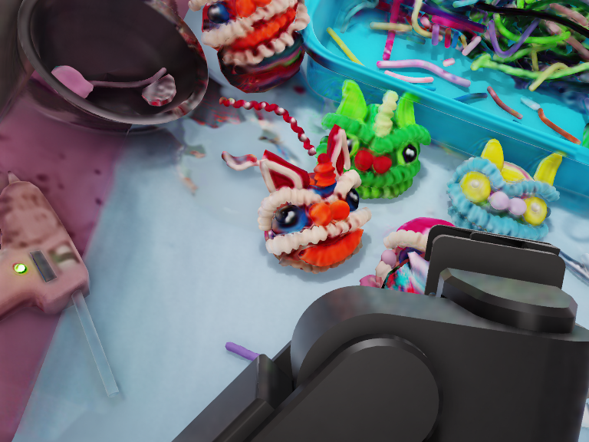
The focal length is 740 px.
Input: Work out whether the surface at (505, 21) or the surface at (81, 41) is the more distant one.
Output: the surface at (505, 21)
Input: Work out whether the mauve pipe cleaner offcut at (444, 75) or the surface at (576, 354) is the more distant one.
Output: the mauve pipe cleaner offcut at (444, 75)
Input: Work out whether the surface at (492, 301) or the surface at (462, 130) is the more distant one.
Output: the surface at (462, 130)
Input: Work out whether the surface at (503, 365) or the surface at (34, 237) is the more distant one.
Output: the surface at (34, 237)
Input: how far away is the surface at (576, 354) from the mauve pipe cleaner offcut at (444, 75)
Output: 483 millimetres
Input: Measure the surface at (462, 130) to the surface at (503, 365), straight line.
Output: 404 millimetres
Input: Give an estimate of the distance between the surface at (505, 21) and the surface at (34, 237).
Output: 484 millimetres
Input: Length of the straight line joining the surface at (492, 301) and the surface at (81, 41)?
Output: 450 millimetres
